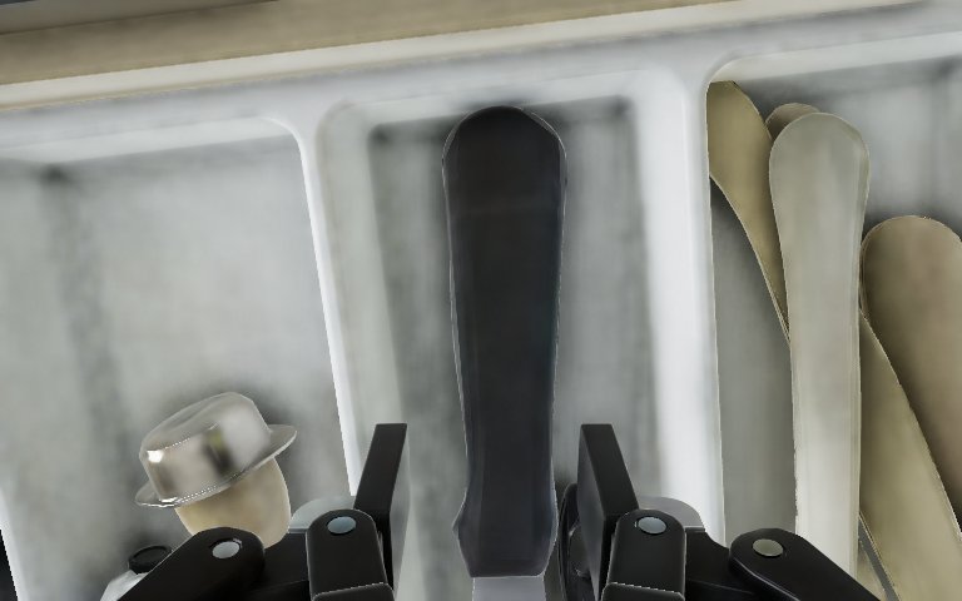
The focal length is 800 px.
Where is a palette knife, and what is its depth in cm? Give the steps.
Position in the image: (489, 172)
Opposite edges: (455, 353), (557, 353)
Size in pixels = 557 - 455 = 102 px
Physical size ≈ 2.9 cm
Distance from the camera = focal length × physical size / size in pixels = 800 × 2.9 / 102 = 22.7 cm
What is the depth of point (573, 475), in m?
0.259
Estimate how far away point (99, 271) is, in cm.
25.0
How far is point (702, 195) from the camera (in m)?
0.195
